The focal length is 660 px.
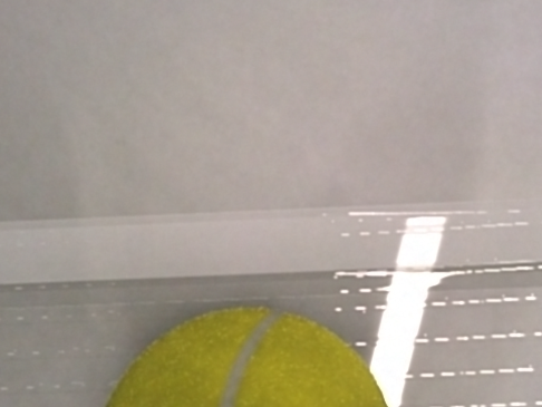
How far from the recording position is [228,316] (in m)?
0.14

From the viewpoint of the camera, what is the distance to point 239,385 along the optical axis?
0.12m

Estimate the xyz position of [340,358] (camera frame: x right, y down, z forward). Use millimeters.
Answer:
(14, 32, 132)

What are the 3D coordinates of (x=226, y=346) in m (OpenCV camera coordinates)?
(-0.008, 0.028, 0.127)

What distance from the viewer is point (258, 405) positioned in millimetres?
116

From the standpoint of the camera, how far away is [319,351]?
0.13 metres

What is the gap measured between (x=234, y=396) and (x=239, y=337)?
0.55 inches

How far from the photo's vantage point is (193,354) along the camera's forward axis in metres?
0.13

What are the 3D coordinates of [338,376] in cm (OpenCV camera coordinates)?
(1.3, 3.4, 12.6)

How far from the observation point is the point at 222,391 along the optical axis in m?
0.12

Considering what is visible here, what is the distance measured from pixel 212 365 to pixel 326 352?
23 millimetres

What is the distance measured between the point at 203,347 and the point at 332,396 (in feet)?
0.09

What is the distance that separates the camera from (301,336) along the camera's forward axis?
0.433 ft

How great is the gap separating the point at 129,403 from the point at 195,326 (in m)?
0.02

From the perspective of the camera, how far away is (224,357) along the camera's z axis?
0.407ft

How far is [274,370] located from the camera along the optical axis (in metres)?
0.12
